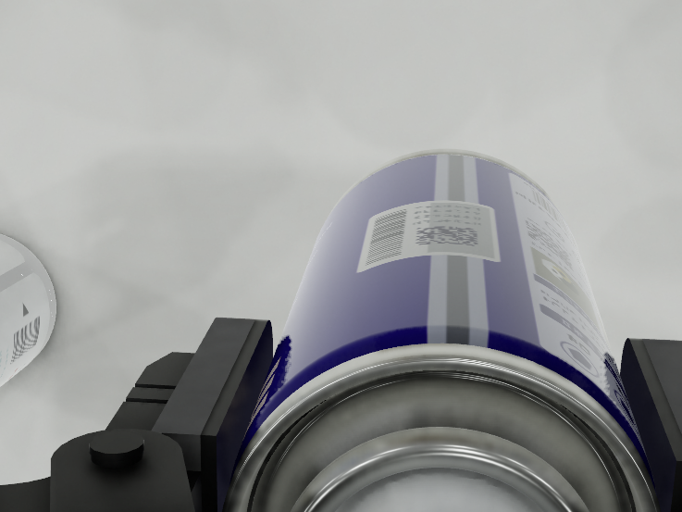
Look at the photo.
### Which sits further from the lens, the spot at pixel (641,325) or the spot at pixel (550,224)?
The farther one is the spot at pixel (641,325).

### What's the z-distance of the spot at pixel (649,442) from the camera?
0.132 m or so.

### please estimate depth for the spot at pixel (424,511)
0.107 m from the camera.

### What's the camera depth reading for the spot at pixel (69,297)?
Roughly 0.326 m from the viewpoint.

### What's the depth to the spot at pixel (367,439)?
Somewhere near 0.117 m.

